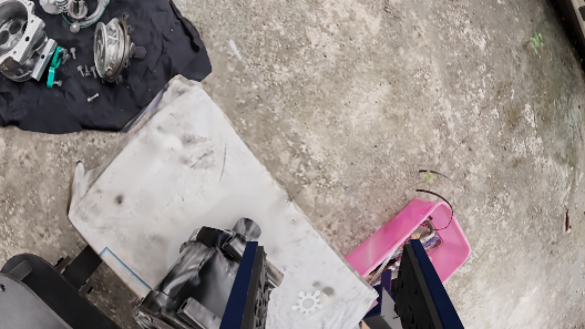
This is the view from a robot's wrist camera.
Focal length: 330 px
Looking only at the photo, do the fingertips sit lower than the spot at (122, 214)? Yes.
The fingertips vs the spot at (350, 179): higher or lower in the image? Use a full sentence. In the image, the fingertips appear lower than the spot at (350, 179).
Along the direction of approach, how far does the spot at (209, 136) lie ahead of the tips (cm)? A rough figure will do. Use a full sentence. The approach depth from the fingertips to the spot at (209, 136) is about 35 cm.
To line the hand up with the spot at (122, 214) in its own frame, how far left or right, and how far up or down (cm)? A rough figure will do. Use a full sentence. The alignment correction needed for the spot at (122, 214) in the gripper's own frame is 29 cm to the left and 17 cm down.
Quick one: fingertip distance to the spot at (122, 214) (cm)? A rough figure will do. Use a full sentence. The gap between the jaw tips and the spot at (122, 214) is about 43 cm.
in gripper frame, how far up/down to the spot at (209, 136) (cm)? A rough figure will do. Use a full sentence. The gripper's vertical error to the spot at (209, 136), expressed in its own frame, is 8 cm down.
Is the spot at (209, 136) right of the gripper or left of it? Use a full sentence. For alignment with the spot at (209, 136), the direction of travel is left.
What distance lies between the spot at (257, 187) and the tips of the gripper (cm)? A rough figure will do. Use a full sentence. The gap between the jaw tips and the spot at (257, 187) is about 39 cm.
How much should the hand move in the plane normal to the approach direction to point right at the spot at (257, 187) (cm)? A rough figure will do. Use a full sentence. The alignment correction needed for the spot at (257, 187) in gripper coordinates is 9 cm to the left and 16 cm down.
